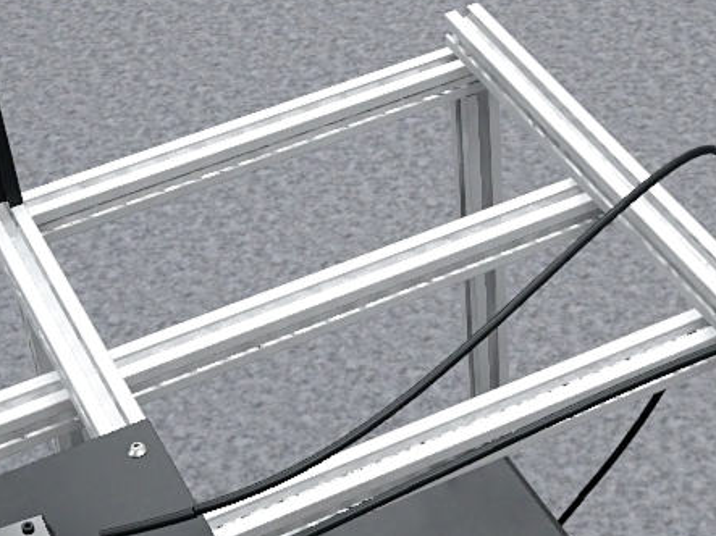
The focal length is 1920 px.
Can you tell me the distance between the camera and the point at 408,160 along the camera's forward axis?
1859 millimetres

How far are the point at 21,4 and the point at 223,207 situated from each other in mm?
446

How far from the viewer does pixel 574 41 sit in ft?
6.522

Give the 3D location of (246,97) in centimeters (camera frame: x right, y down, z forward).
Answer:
(-11.4, -17.4, 195.6)

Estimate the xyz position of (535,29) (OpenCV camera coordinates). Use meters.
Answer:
(0.187, -0.250, 2.009)

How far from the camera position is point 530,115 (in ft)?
3.048

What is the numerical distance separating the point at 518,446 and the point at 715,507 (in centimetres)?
74.5

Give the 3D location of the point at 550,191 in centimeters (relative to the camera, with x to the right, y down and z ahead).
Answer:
(9.0, -3.6, 89.4)

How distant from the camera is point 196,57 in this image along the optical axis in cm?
201.7

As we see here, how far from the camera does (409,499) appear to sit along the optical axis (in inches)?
42.00

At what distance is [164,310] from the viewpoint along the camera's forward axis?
172.3 centimetres

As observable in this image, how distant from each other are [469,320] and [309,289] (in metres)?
0.266

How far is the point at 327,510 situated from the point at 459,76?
0.947 feet

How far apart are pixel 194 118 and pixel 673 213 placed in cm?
114.0

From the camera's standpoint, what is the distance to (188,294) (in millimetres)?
1737

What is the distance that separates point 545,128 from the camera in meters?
0.907

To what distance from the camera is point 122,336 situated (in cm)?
170.2

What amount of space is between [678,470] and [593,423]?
0.275ft
